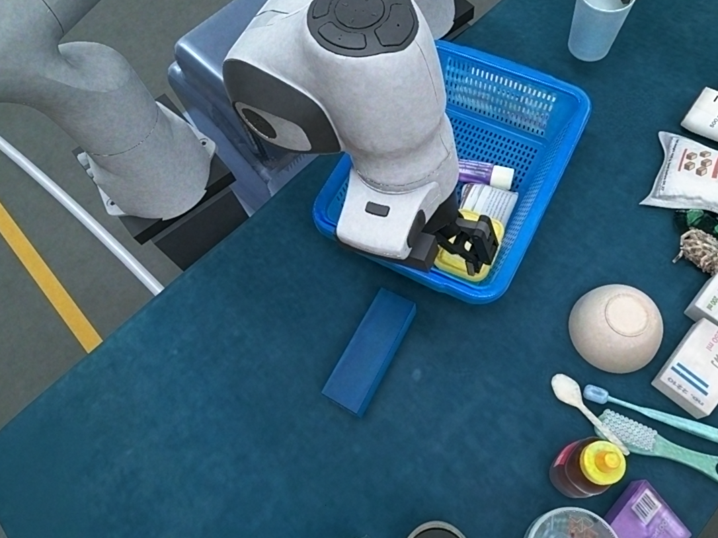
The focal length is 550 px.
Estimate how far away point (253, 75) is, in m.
0.396
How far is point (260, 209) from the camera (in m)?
0.830
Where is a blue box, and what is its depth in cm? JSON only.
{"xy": [361, 369], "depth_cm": 68.6}
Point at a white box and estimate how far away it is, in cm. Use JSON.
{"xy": [705, 383], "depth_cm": 66.5}
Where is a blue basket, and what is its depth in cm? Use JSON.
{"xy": [523, 221], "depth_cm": 69.5}
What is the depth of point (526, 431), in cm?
68.5
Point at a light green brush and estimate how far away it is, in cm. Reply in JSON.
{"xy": [642, 439], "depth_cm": 65.4}
